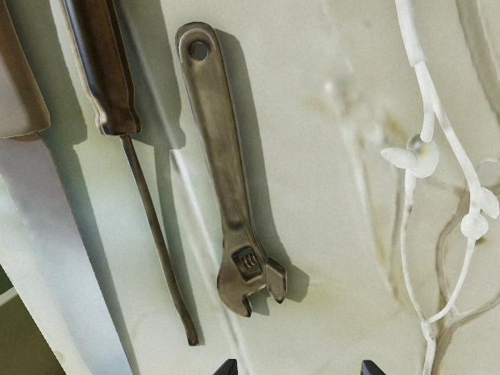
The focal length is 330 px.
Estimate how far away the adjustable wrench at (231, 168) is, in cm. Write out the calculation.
Physical span ≈ 14.8 cm
Endpoints: (207, 24), (253, 292)
Span in the image = √((253 - 207)² + (292 - 24)²) = 272 px
Depth = focal length · physical span / span in the image = 330 · 14.8 / 272 = 18.0 cm
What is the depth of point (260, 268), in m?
0.202
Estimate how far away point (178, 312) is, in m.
0.224
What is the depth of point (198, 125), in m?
0.174
